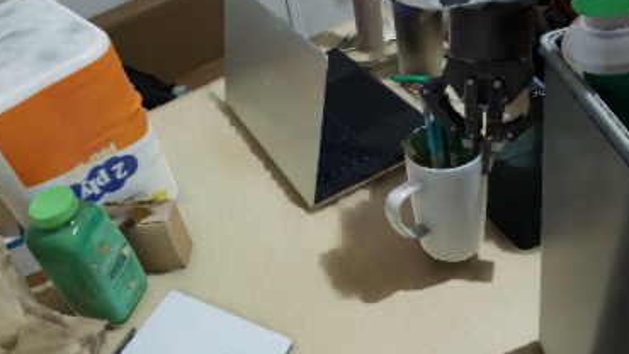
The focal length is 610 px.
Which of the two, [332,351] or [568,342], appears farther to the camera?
[332,351]

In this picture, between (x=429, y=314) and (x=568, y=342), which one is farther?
(x=429, y=314)

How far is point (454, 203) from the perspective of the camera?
0.67 m

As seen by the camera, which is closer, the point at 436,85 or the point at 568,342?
the point at 568,342

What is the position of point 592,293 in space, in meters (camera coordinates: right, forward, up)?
(0.199, 0.467, -0.084)

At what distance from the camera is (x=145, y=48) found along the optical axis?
178.0 cm

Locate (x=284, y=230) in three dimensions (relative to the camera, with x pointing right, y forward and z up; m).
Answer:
(-0.043, 0.850, -0.075)

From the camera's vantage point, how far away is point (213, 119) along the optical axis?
1.08 m

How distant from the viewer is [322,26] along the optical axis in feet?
7.43

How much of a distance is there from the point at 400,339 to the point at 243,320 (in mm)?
186

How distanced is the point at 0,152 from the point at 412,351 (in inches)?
20.96

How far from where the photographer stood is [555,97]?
1.472ft

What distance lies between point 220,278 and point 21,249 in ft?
0.92

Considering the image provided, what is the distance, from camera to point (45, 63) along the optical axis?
72.0 cm

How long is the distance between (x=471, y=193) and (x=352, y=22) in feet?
2.21

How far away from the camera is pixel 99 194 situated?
813 millimetres

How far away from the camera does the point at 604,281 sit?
1.438 ft
